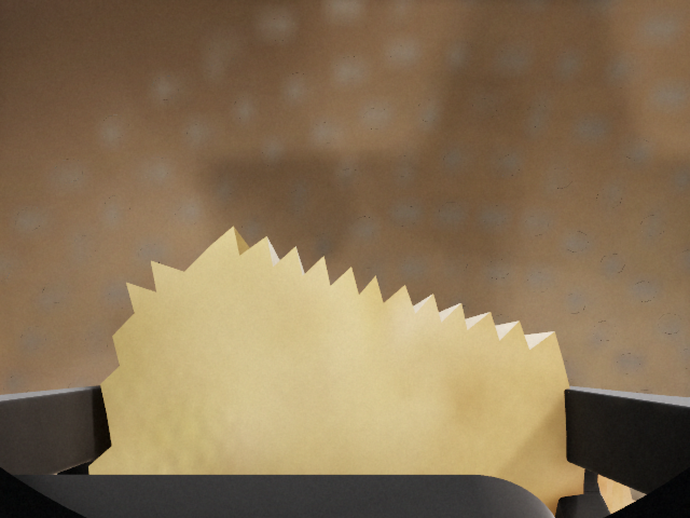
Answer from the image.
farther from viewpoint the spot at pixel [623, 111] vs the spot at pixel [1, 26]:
the spot at pixel [623, 111]
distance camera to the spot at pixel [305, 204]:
0.184 m
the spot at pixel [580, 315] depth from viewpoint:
0.199 m
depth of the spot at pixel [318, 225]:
0.188 m
